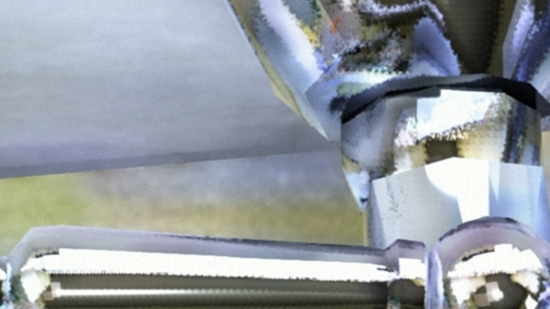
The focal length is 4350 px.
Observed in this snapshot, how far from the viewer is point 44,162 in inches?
31.37

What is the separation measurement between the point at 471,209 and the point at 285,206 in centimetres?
14.9

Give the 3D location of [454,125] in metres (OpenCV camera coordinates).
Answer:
(0.027, -0.004, 0.644)

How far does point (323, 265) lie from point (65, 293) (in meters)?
0.035

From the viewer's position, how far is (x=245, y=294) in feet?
1.893

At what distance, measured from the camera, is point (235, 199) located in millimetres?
785

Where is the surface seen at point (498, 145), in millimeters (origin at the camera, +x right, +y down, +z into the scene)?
(33, -1, 646)

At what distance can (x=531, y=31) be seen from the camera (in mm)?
646

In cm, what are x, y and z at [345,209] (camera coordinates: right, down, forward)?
(1.3, 1.0, 78.5)

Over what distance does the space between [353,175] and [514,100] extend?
0.027 metres

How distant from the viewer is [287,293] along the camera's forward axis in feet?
1.894

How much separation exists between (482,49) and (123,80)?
13.0 cm

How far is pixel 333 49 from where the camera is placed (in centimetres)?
64.7

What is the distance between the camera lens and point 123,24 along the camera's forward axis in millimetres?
735

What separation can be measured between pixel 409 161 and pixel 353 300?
2.72 inches

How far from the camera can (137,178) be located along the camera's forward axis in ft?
2.577

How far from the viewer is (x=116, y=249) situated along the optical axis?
1.892 feet
